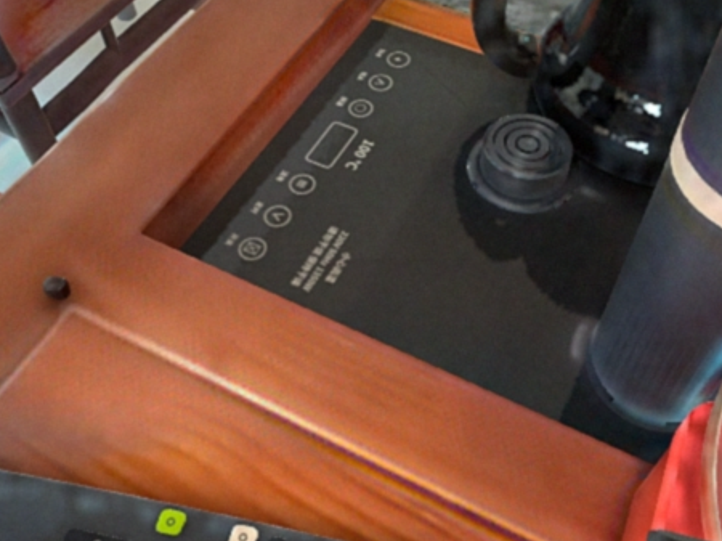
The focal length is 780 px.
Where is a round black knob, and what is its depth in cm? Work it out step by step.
Location: (533, 172)
Opposite edges: (466, 163), (577, 163)
Span in the image = 577 - 466 = 111 px
Actual span ≈ 5.6 cm
Distance = focal length × actual span / span in the image = 780 × 5.6 / 111 = 39.4 cm
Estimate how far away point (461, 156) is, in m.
0.399
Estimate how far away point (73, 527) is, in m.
0.246
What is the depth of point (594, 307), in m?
0.345
